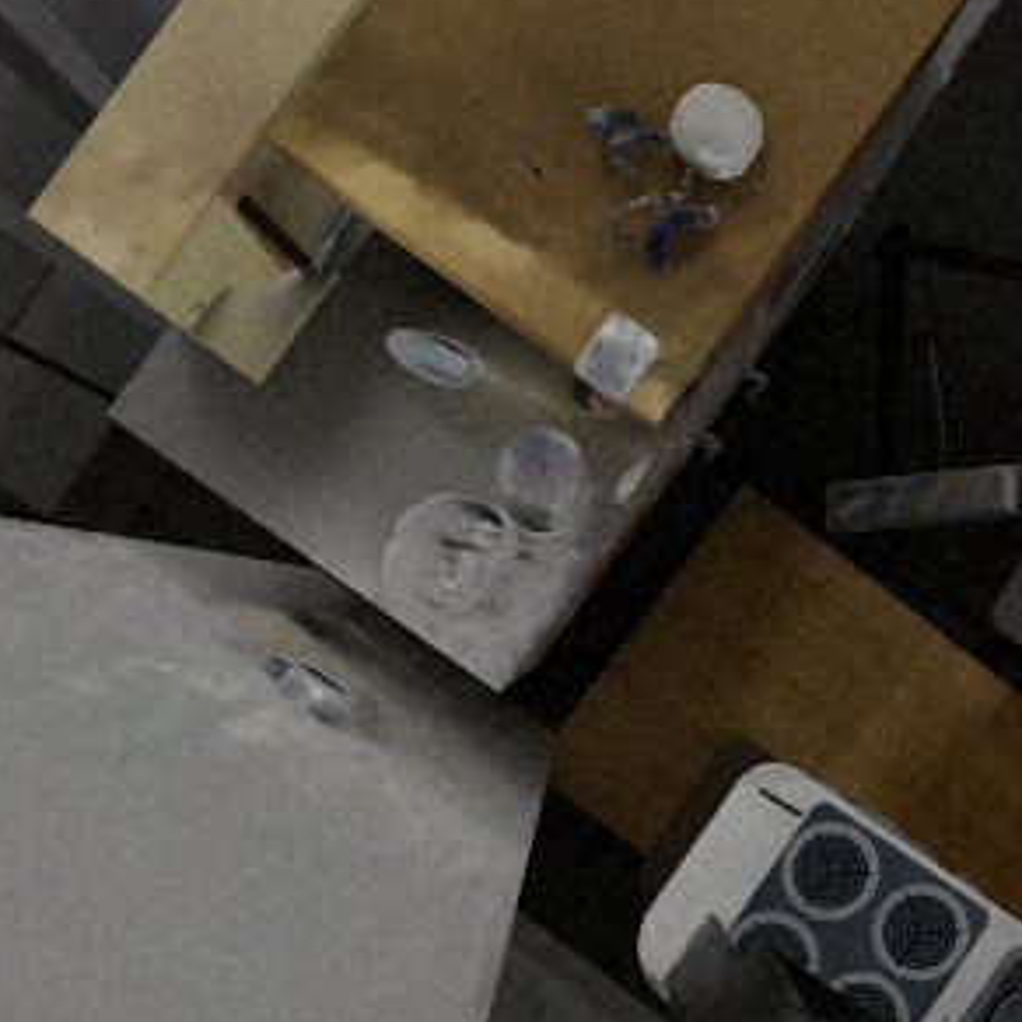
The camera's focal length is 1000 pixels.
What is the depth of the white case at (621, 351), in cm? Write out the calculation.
Physical span ~ 5.0 cm
Edges: (595, 387), (639, 327)
Span in the image = sqrt((639 - 595)**2 + (387 - 327)**2) = 74 px
Distance = focal length * physical span / span in the image = 1000 * 5.0 / 74 = 67.6 cm
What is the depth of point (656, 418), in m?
0.70
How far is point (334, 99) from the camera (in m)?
0.69
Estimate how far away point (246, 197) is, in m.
0.72
